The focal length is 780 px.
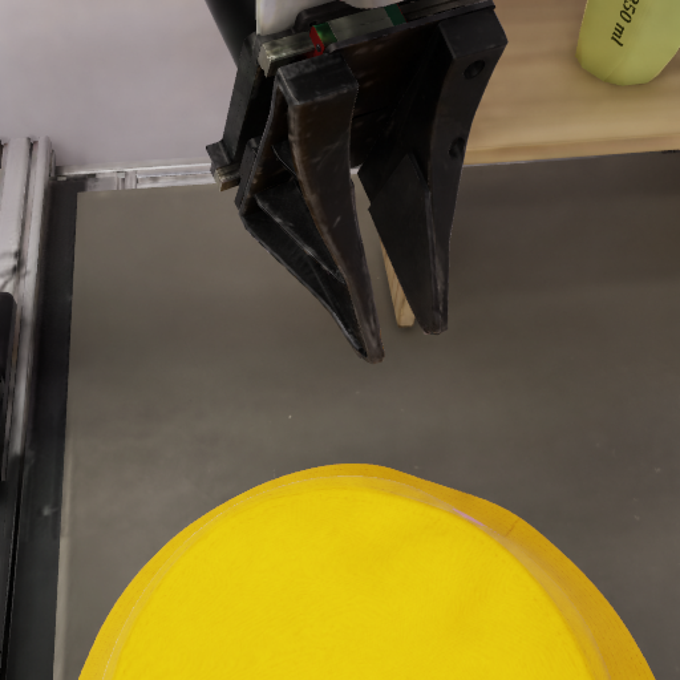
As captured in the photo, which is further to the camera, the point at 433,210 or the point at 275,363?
the point at 275,363

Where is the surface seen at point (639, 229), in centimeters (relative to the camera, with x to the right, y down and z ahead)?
(30.1, -11.1, 77.9)

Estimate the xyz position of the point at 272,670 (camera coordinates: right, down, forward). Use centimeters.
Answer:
(-1.9, 9.2, 21.6)

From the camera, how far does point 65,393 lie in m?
0.667

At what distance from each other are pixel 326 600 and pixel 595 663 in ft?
0.257

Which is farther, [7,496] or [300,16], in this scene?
[7,496]

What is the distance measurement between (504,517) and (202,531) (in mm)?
153

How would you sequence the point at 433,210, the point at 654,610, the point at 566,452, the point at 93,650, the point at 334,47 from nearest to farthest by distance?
the point at 334,47 < the point at 433,210 < the point at 93,650 < the point at 654,610 < the point at 566,452

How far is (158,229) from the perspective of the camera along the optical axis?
0.755 meters

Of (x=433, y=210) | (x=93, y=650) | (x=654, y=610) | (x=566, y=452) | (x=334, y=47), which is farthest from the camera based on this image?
(x=566, y=452)

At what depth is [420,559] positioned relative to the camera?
0.228 m

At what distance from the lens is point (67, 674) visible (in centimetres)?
54.0

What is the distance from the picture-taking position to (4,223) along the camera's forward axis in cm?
74.7

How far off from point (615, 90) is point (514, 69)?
74 millimetres

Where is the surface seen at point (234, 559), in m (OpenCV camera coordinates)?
(-0.032, 0.066, 0.232)

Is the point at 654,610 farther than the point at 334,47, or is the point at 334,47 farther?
the point at 654,610

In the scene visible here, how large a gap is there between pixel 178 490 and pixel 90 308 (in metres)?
0.198

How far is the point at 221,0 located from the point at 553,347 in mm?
505

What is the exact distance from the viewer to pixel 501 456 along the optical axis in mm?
641

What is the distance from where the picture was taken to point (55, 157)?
82.9 cm

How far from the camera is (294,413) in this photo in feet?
2.147

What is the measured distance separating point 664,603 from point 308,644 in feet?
1.500

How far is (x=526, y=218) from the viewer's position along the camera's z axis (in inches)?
30.74
